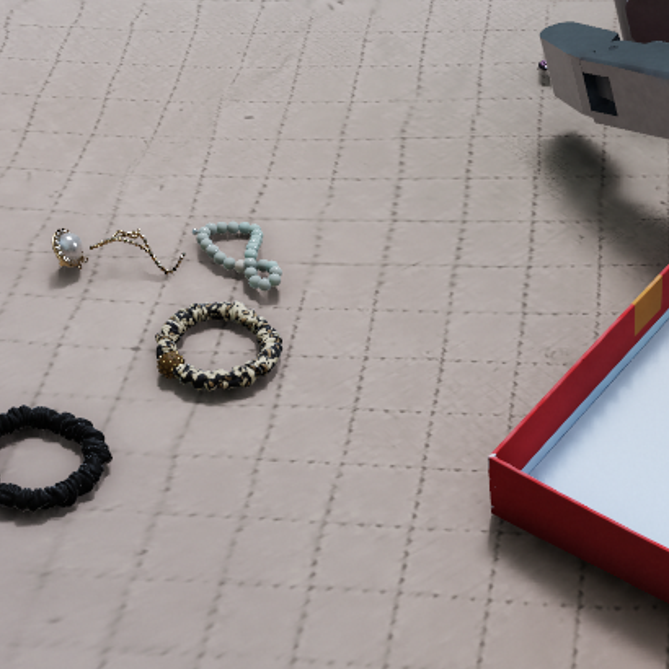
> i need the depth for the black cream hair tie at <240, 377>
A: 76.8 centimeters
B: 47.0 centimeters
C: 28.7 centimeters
A
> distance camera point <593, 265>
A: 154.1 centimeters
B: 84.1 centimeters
B
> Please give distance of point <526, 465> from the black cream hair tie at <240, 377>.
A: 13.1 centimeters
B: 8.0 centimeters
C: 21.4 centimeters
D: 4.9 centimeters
A
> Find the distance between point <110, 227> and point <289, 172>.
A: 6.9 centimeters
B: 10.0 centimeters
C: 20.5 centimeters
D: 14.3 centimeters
B
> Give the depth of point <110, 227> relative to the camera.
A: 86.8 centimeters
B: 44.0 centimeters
A
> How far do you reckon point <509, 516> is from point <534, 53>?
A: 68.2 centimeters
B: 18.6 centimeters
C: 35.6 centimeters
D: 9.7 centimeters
C
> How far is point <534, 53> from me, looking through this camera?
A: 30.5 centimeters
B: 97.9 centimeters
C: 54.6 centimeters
B
